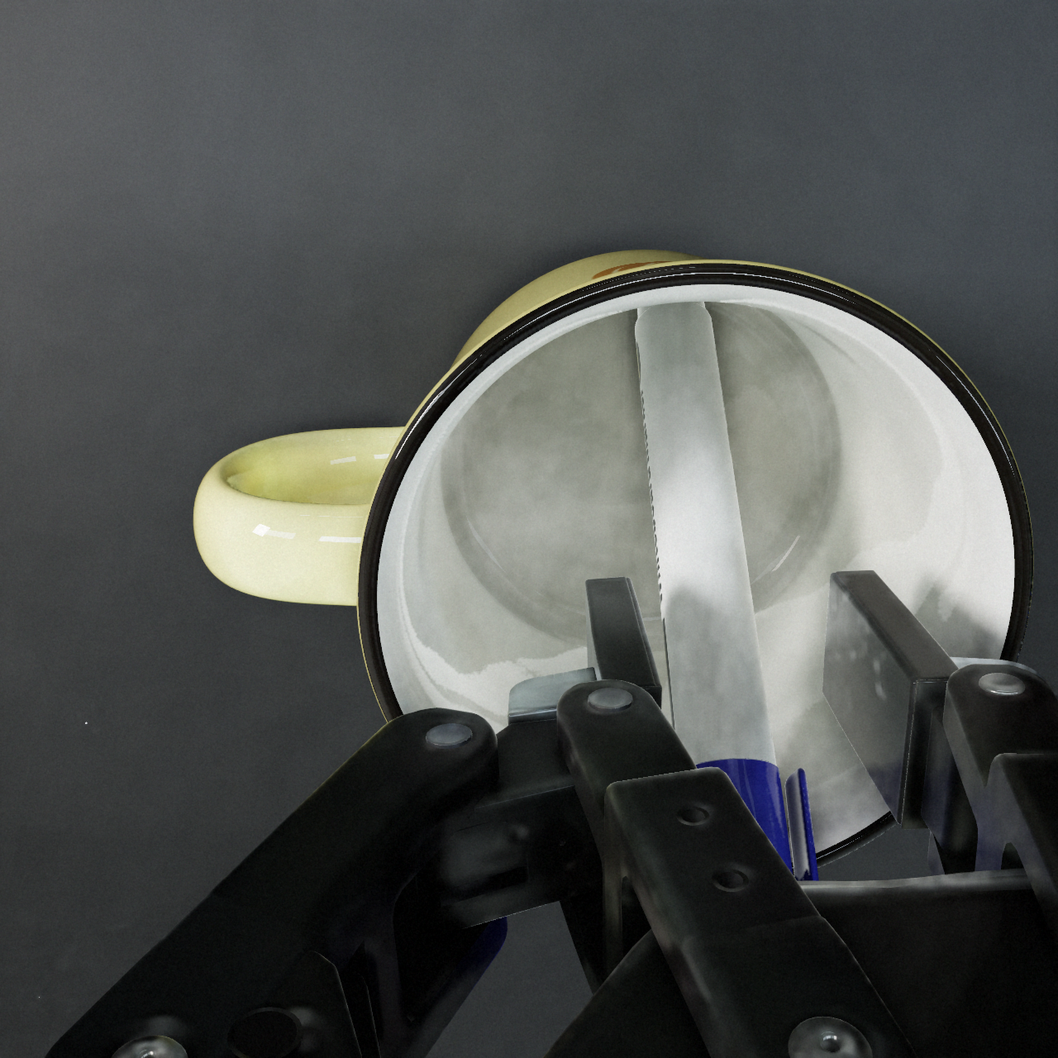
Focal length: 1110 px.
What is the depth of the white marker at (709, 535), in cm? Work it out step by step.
True size ≈ 1.5 cm
Edge pixels: (654, 544), (742, 531)
Apparent size = √((742 - 654)² + (544 - 531)²) = 89 px
Depth = focal length × true size / apparent size = 1110 × 1.5 / 89 = 18.7 cm
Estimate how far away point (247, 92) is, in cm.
21.5
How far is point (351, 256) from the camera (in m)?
0.23
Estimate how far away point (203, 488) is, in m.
0.18
